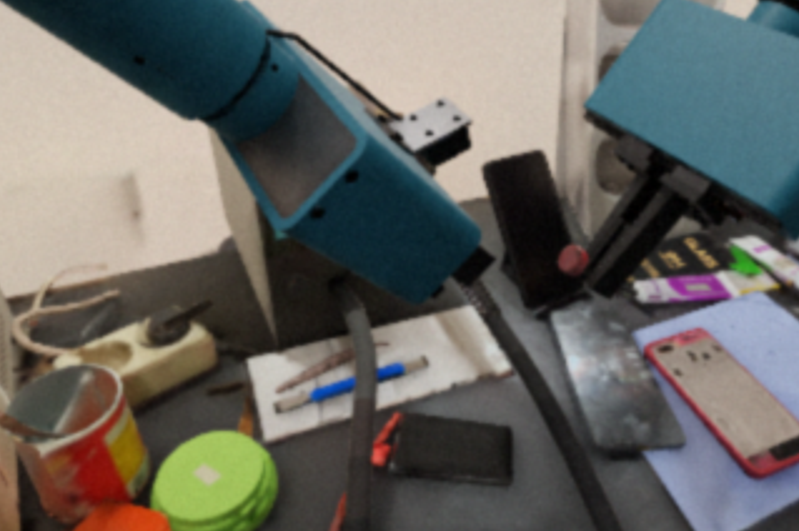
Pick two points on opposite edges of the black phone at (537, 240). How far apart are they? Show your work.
Physical size ≈ 15.2 cm
Edge pixels: (511, 155), (556, 300)
Size in the image = √((556 − 511)² + (300 − 155)²) = 152 px
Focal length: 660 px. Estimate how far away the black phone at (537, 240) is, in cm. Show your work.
Distance = focal length × physical size ÷ size in the image = 660 × 15.2 ÷ 152 = 66.0 cm
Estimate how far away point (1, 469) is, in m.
0.434
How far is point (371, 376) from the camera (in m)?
0.500
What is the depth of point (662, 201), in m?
0.358
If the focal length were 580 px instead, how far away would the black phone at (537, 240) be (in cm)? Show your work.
Distance = focal length × physical size ÷ size in the image = 580 × 15.2 ÷ 152 = 58.0 cm
